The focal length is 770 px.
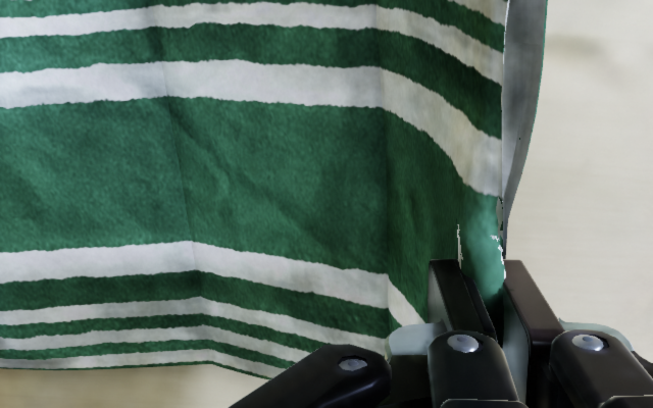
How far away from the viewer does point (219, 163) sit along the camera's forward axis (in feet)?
0.88

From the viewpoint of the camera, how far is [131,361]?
306 millimetres

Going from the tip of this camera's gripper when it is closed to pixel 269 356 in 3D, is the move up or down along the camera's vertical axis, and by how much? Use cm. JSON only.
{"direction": "down", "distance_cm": 3.6}

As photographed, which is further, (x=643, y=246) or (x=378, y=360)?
(x=643, y=246)

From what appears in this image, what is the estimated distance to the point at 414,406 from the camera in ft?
0.38

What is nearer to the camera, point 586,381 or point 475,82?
point 586,381

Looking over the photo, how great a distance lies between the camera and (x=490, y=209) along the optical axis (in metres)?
0.16

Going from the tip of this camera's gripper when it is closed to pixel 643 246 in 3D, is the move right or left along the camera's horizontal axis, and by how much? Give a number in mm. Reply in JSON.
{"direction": "right", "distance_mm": 92}

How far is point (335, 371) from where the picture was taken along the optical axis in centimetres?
11.5

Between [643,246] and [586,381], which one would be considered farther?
[643,246]

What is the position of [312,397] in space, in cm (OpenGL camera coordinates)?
(-0.2, -2.7, -10.8)

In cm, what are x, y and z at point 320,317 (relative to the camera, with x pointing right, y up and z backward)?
(-0.2, -4.0, -26.9)

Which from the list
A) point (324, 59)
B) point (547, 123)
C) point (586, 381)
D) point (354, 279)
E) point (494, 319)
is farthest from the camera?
point (547, 123)

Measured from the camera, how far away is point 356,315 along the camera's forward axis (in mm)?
260

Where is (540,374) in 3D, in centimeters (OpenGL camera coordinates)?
(3.6, -2.9, -13.0)

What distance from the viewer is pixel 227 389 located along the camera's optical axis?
1.047ft

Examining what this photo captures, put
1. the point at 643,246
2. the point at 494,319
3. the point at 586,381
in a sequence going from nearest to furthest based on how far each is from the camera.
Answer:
the point at 586,381 < the point at 494,319 < the point at 643,246

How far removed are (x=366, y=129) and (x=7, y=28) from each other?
125mm

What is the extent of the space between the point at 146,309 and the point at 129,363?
0.03 meters

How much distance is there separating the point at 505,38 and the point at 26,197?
0.628 ft

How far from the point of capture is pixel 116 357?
0.30 m

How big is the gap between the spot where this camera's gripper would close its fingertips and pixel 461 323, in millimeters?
34

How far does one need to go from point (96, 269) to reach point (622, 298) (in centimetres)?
20.8

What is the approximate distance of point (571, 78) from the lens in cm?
27.7

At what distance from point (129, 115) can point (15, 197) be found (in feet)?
0.17

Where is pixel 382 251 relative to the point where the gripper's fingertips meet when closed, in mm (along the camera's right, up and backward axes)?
(-14, 6, -78)

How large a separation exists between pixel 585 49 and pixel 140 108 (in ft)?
0.52
